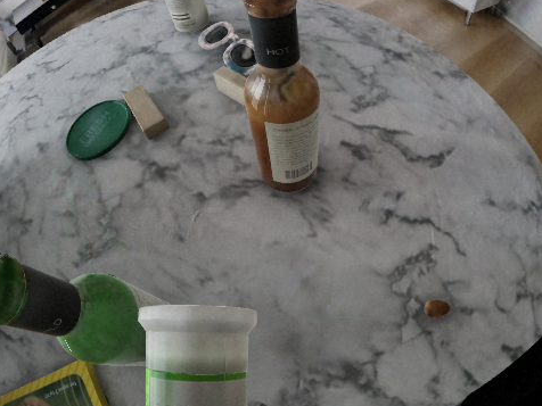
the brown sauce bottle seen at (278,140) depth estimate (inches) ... 7.9
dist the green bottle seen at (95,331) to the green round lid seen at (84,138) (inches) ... 10.5
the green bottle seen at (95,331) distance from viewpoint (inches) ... 4.6
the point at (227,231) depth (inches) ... 9.8
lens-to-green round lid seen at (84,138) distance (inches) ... 12.1
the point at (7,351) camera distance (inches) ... 8.1
